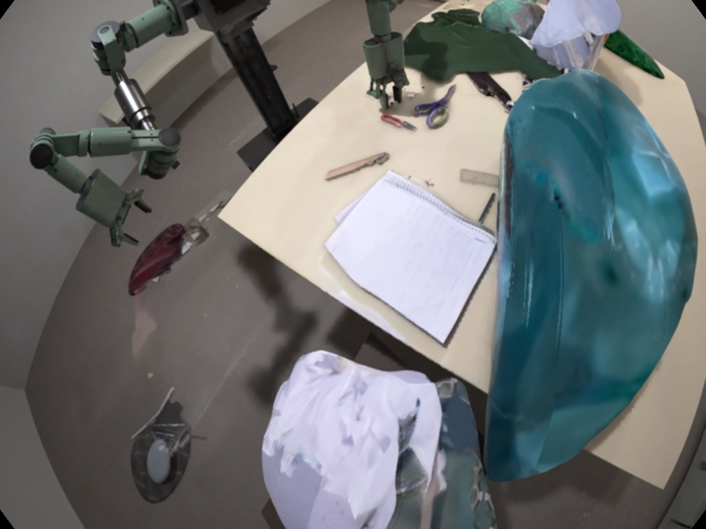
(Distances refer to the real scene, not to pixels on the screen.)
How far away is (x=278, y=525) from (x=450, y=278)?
2.644ft

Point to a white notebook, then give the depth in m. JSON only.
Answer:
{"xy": [397, 233], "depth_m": 0.563}

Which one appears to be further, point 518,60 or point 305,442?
point 518,60

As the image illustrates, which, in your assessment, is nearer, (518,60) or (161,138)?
(161,138)

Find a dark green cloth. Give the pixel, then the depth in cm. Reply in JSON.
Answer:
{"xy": [430, 52], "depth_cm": 77.7}

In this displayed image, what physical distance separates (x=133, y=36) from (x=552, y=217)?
1.015 metres

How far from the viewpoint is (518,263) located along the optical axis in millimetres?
370

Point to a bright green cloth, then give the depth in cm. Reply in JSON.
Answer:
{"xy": [606, 45], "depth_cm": 70.3}

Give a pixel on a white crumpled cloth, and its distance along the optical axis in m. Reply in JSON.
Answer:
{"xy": [382, 441], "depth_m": 0.428}

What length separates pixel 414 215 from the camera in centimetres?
56.9

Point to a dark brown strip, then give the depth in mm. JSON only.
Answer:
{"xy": [479, 80], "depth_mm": 695}

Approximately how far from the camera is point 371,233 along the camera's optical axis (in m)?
0.573

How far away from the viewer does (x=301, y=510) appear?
18.62 inches

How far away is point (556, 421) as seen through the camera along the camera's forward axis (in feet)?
0.920

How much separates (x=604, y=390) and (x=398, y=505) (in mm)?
386

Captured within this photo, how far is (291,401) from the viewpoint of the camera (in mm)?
550

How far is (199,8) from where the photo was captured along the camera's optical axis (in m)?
0.545

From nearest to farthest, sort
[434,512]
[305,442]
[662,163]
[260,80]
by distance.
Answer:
1. [662,163]
2. [434,512]
3. [305,442]
4. [260,80]

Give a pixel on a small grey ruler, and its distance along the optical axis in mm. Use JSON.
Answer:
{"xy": [471, 175], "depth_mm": 596}

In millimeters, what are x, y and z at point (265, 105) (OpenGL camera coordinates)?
(-421, 767, -1246)

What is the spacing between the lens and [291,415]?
1.756 ft

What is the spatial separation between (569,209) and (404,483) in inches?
19.41

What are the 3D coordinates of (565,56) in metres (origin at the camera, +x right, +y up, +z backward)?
(0.666, 0.651, -0.593)
